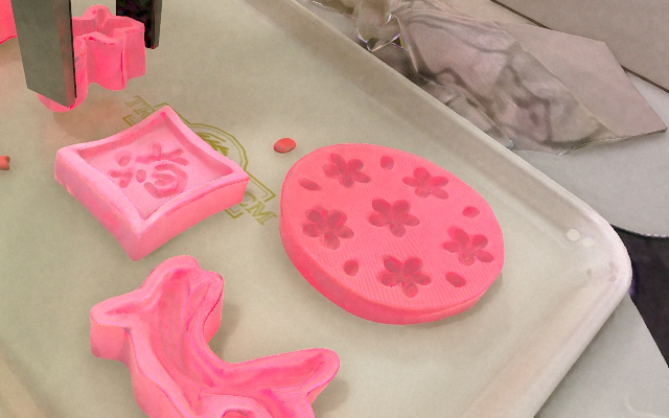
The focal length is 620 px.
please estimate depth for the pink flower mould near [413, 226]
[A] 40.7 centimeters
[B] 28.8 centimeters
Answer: [B] 28.8 centimeters
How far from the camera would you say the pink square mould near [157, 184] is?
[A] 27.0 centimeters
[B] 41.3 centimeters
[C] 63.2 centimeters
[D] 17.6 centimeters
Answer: [A] 27.0 centimeters
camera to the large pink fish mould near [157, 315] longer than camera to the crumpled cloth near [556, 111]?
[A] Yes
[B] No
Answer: [B] No
